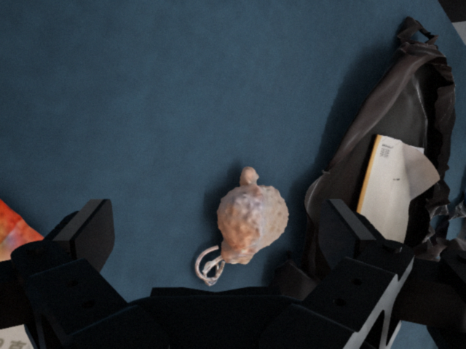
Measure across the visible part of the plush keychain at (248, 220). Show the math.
Real size ≈ 10.0 cm
Endpoints: (204, 281), (273, 186)
Size in pixels = √((273 − 204)² + (281 − 186)²) = 117 px
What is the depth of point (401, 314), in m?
0.102
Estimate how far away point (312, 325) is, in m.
0.062
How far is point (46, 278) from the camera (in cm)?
7.8
